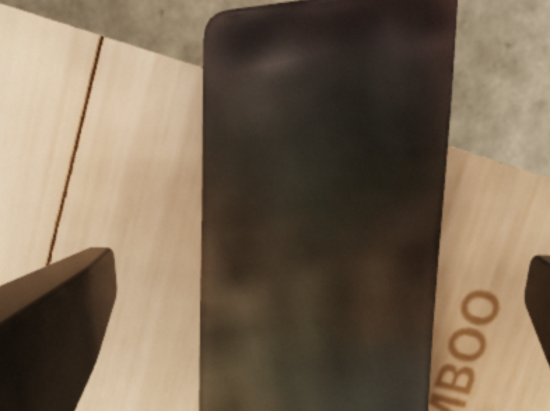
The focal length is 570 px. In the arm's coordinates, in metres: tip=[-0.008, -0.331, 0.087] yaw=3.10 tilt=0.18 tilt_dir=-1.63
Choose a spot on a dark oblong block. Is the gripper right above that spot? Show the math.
Dark oblong block: at (354, 242)
Going straight down, the gripper lands at: (319, 268)
Offset right in the image ≈ 0.007 m
Offset up in the image ≈ 0.005 m
Image right, in the arm's axes = (cos(yaw), sin(yaw)) = (cos(3.10), sin(3.10)) = (-0.999, 0.042)
Image up, in the arm's axes = (-sin(yaw), cos(yaw)) = (-0.042, -0.999)
Move = offset right * image right + offset up * image up = 0.007 * (-0.999, 0.042) + 0.005 * (-0.042, -0.999) = (-0.007, -0.005) m
Goal = tip + move = (-0.008, -0.331) + (-0.007, -0.005) = (-0.015, -0.336) m
Distance to move = sqrt((-0.007)^2 + (-0.005)^2) = 0.009 m
Lined up (within 0.02 m)? 0.009 < 0.02, so yes
